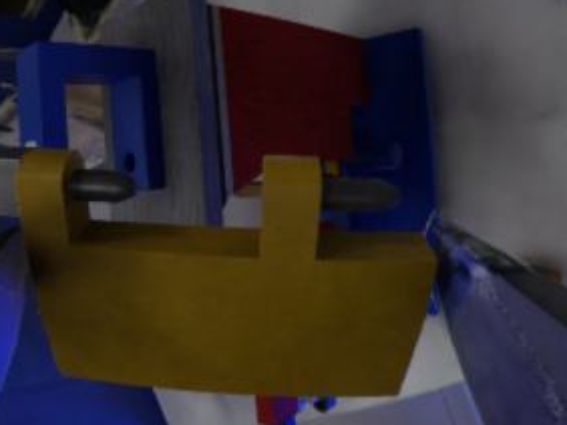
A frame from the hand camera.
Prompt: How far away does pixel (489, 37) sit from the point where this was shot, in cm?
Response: 29.6 cm.

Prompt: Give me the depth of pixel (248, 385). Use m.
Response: 0.106 m.

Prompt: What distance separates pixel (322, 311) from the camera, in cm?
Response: 9.4 cm.

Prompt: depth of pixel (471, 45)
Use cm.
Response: 30.5 cm.

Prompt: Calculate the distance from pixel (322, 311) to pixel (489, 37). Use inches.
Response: 10.7 in.

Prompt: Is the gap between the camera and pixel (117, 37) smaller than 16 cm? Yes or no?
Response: No.

